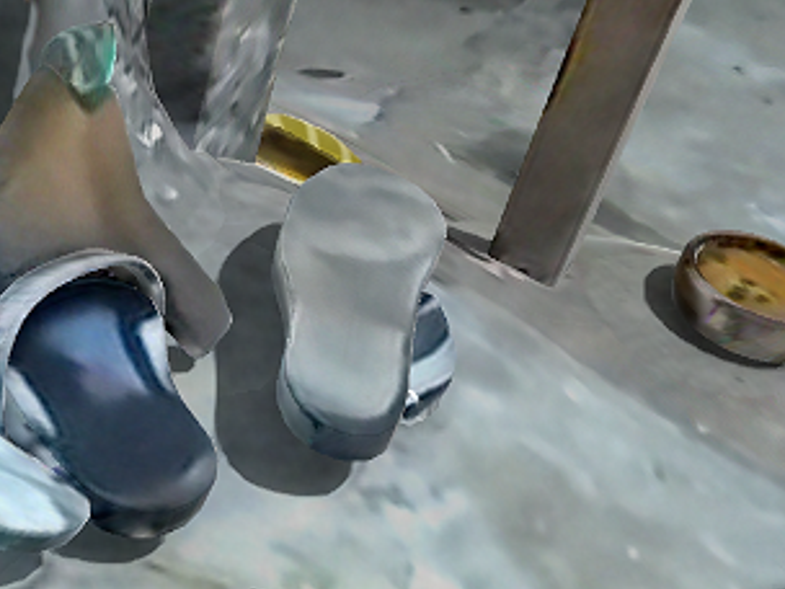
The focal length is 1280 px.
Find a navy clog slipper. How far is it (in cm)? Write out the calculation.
Position in the image: (109, 370)
Endpoints: (43, 266), (132, 536)
Apparent span = √((132 - 43)² + (536 - 266)²) = 284 px
Physical span ≈ 14.0 cm
Distance from the camera = focal length × physical span / apparent span = 1280 × 14.0 / 284 = 63.1 cm
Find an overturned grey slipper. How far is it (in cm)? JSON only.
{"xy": [336, 228], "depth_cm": 73.3}
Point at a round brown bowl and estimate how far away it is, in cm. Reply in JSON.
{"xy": [713, 272], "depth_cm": 90.3}
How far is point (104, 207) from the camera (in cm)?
65.6
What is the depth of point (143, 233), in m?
0.665
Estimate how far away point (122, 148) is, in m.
0.665
